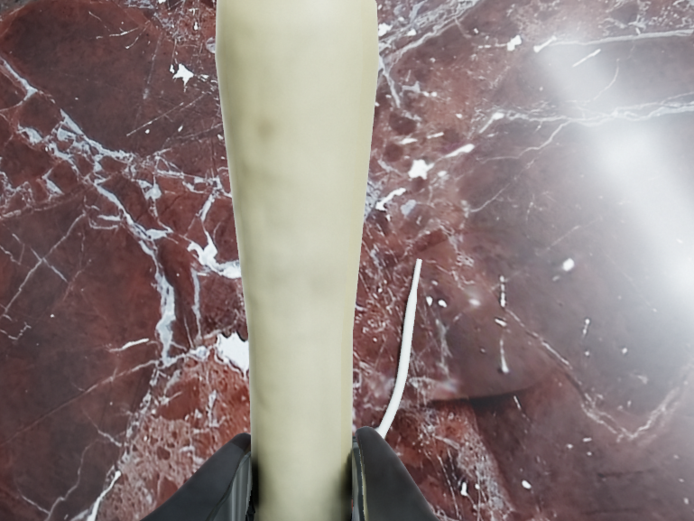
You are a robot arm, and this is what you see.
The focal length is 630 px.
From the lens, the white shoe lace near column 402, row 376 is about 27.6 cm away.
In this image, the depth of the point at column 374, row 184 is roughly 30.9 cm.
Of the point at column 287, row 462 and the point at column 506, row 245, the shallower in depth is the point at column 287, row 462.
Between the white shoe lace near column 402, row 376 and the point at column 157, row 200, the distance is 15.6 cm.
